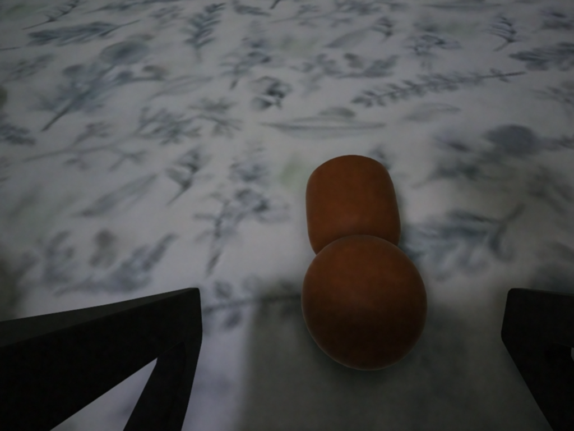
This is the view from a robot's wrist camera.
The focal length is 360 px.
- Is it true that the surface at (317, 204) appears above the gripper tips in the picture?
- Yes.
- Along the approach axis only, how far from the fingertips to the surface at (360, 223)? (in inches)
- About 0.8 inches, forward only.
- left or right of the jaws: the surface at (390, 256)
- The answer is right.
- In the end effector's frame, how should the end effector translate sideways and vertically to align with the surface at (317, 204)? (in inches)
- The alignment correction needed for the surface at (317, 204) in the tool frame is 0.3 inches to the left and 0.8 inches up.
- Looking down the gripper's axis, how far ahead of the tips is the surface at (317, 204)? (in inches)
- 1.3 inches ahead.
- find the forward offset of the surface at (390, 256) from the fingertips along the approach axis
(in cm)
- Approximately 0.8 centimeters.
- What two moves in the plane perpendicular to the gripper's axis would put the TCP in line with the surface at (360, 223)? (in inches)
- Move 0.2 inches to the right and 0.7 inches up.
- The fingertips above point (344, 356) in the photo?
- Yes.
